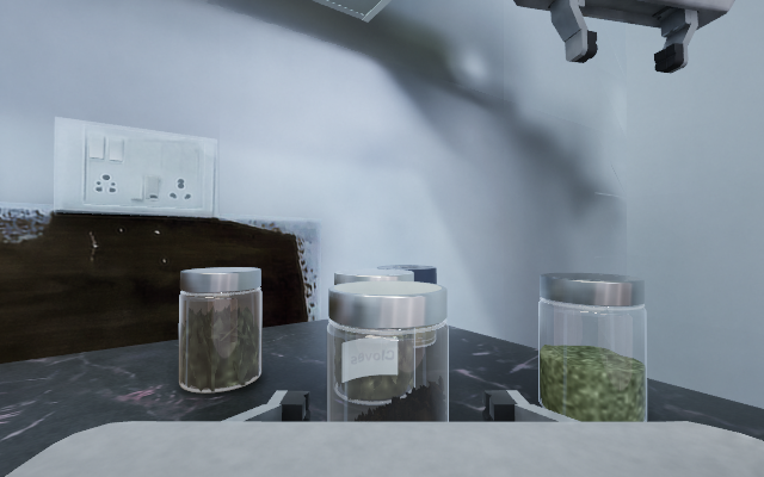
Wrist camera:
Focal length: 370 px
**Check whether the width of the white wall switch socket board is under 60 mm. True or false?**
False

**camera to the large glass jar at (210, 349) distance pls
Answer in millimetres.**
Around 350 mm

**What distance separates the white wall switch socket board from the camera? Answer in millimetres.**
Around 669 mm

